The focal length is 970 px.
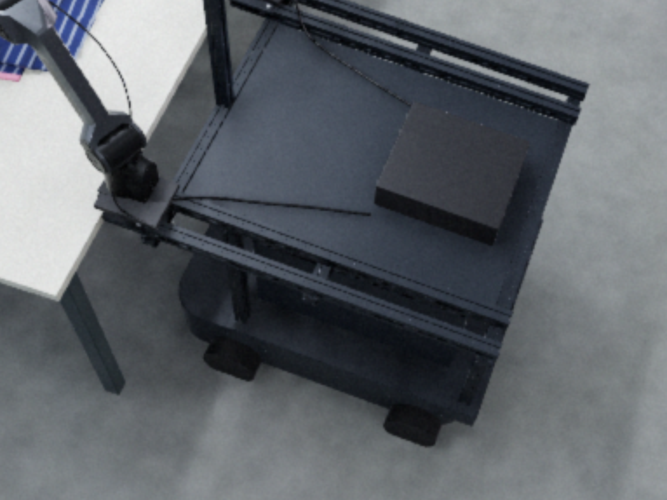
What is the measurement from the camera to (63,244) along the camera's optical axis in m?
1.876

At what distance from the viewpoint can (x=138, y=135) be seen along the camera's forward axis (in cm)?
178.7

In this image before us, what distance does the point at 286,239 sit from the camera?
191.0 centimetres

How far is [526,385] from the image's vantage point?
2.537 meters

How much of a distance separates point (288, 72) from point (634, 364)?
123.4cm

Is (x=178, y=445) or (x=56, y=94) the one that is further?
(x=178, y=445)

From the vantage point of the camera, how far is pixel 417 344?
226.5cm

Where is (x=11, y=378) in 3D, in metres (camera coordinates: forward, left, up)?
(2.516, 0.805, -0.326)

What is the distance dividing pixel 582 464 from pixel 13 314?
152.8cm

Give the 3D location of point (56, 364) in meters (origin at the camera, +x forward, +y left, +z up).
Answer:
(2.537, 0.700, -0.294)

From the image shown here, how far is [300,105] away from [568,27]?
1418mm

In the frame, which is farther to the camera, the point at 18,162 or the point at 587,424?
the point at 587,424

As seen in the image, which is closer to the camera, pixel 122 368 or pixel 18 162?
pixel 18 162

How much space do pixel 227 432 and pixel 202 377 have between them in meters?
0.165

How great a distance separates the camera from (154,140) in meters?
2.882

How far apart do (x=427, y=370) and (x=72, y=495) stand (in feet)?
2.964

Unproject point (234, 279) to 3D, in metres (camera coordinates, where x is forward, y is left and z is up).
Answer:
(2.172, 0.217, -0.066)

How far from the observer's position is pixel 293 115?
2.084 m

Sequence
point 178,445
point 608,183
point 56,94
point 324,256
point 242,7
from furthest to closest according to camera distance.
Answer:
point 608,183
point 178,445
point 242,7
point 56,94
point 324,256

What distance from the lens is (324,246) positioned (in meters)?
1.905

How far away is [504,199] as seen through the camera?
1916mm

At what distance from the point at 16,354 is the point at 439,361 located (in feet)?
3.563

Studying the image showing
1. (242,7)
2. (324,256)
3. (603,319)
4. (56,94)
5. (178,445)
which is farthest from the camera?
(603,319)
